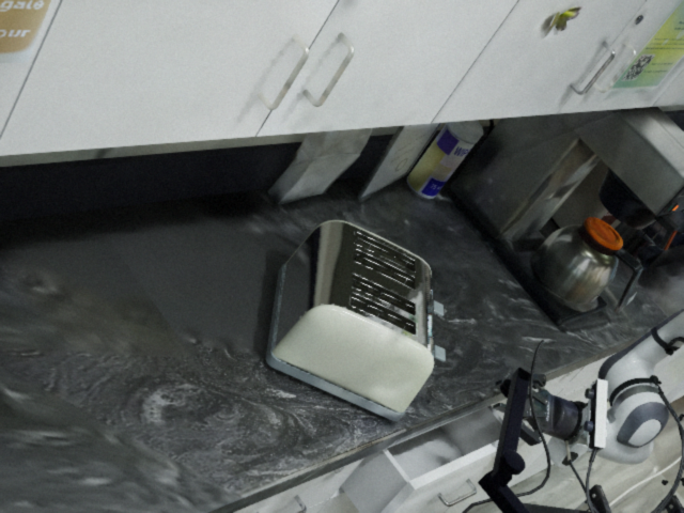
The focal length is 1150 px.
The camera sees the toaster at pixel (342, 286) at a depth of 1.91 m.
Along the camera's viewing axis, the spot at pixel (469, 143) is 2.53 m out.
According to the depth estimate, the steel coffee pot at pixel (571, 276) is 2.53 m from the camera.
